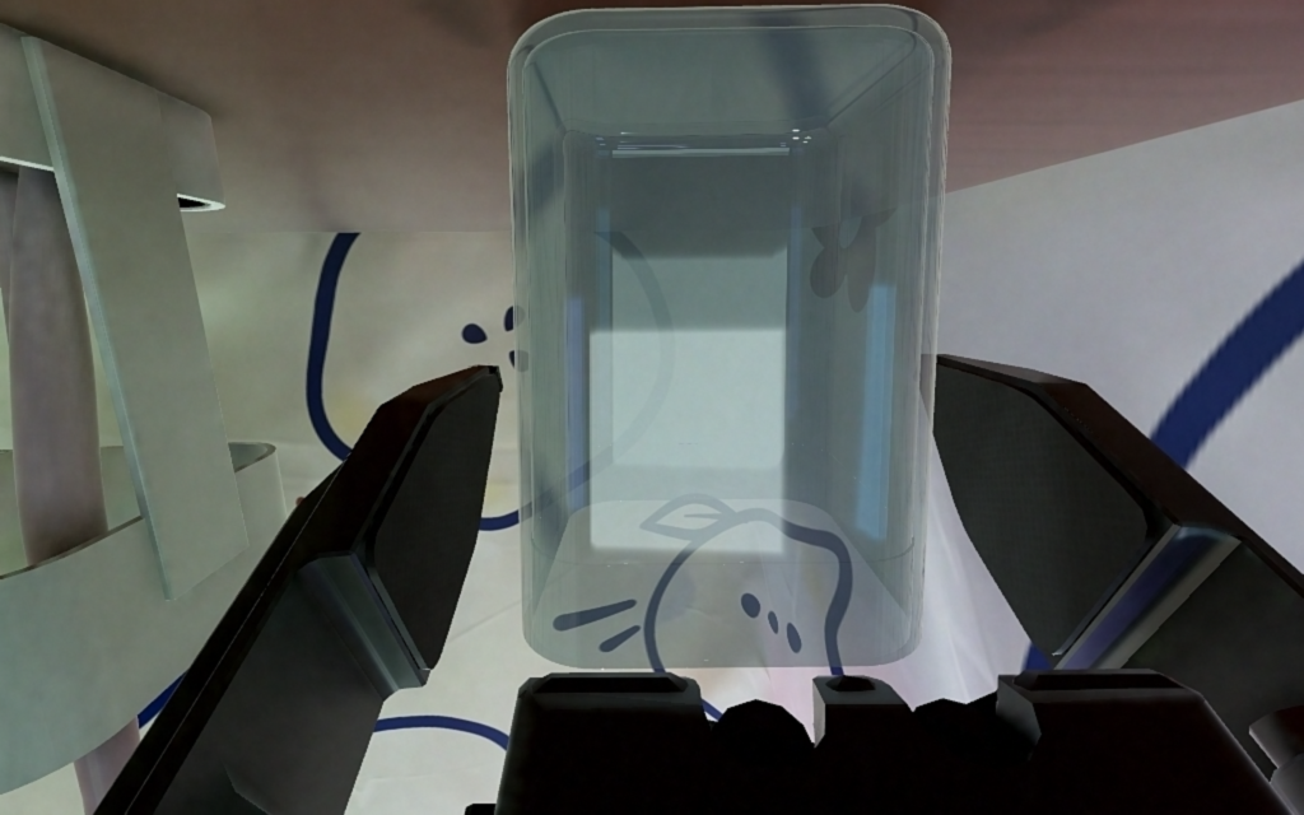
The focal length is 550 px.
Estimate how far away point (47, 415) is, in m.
0.092
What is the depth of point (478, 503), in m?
0.093
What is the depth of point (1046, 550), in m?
0.072
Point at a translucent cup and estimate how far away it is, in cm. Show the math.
Location: (651, 532)
Edges: (728, 6), (734, 667)
Size in pixels = sqrt((734 - 728)^2 + (667 - 6)^2) = 661 px
Actual size: about 9.8 cm
Distance = focal length * actual size / size in pixels = 550 * 9.8 / 661 = 8.2 cm
